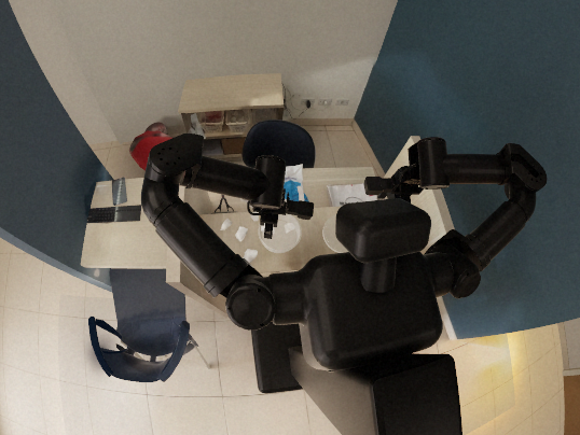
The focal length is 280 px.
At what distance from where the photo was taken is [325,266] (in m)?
0.481

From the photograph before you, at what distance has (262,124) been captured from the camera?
4.701 feet

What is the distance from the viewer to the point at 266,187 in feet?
2.094

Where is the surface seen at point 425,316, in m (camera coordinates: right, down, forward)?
(0.240, 0.179, 0.439)

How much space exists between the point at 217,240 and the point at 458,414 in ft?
1.668

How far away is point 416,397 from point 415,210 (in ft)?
0.973

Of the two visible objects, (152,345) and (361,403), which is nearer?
(361,403)

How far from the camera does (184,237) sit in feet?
1.515

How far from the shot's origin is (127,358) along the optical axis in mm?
1190

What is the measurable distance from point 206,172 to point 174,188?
0.087 meters

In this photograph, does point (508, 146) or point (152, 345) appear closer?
point (508, 146)

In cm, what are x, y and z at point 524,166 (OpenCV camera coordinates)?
(55.7, -11.3, 49.1)

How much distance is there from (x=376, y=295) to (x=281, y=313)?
167mm

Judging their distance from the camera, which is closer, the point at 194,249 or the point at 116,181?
the point at 194,249

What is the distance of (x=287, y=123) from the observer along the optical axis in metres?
1.424

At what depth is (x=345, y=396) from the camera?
0.441 m

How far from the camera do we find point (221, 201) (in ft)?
4.427
